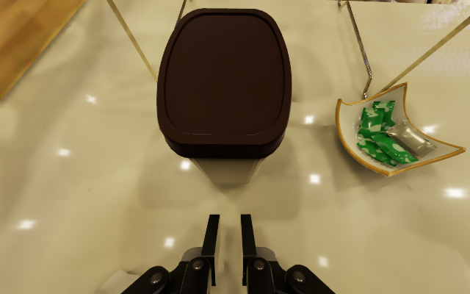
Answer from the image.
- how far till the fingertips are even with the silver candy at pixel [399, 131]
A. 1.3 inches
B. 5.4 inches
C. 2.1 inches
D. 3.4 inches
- C
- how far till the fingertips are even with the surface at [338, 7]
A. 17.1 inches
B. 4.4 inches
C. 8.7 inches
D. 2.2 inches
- C
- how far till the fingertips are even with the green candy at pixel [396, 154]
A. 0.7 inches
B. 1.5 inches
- B
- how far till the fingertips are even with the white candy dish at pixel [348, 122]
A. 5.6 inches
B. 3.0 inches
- B
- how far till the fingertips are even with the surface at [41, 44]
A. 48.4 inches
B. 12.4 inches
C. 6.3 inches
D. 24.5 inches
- C
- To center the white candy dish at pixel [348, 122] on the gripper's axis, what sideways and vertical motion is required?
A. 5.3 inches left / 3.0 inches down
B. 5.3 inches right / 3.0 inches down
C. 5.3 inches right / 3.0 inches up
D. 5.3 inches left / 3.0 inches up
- C
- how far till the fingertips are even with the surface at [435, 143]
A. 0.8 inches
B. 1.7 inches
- B
